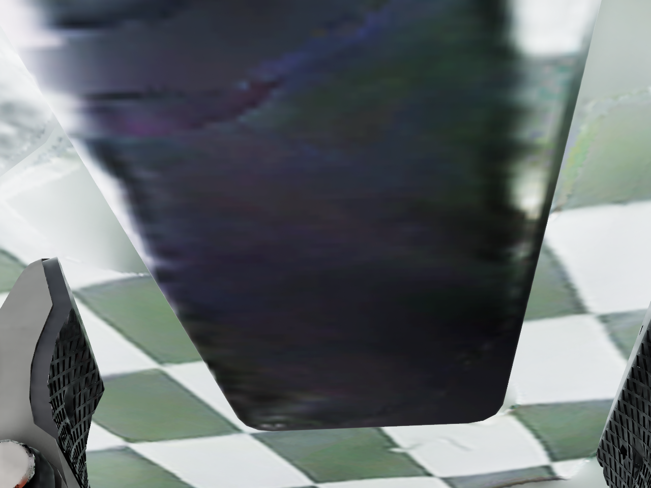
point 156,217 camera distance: 13.1 cm
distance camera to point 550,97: 11.4 cm
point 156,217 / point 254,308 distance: 3.0 cm
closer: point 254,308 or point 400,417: point 254,308
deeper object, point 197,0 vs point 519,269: point 519,269
